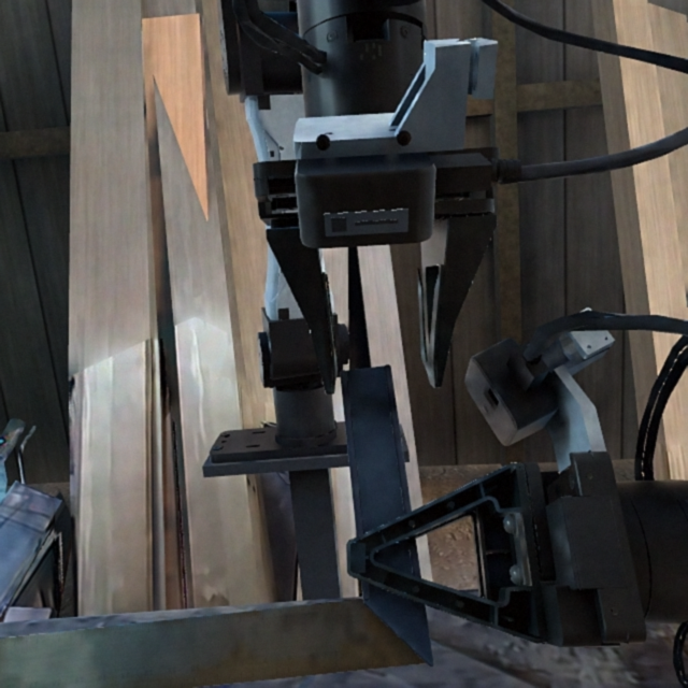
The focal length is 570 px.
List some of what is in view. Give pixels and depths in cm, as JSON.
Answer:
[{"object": "leaning plank", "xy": [105, 239], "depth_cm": 120.1}]

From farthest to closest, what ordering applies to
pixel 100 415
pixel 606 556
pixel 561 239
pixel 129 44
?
pixel 561 239, pixel 129 44, pixel 100 415, pixel 606 556

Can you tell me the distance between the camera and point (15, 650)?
24.8 centimetres

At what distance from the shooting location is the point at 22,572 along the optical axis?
1.118m

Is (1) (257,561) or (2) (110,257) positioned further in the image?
(2) (110,257)

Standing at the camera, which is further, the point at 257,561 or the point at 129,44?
the point at 129,44

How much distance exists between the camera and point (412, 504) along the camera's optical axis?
139.0 cm

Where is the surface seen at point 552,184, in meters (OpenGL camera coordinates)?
(0.716, 0.549, -1.954)

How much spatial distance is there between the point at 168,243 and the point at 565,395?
1121mm

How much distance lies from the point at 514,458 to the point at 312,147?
2074mm

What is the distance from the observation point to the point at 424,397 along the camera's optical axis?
6.926ft

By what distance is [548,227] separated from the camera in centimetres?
198.4

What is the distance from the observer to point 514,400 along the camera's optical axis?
263 mm

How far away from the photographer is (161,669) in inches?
9.46

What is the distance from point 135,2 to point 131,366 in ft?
2.990

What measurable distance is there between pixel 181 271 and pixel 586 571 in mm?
1147

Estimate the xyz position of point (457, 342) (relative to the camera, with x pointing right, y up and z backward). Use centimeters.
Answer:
(41.3, 0.6, -206.8)

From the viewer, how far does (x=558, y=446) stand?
285 millimetres
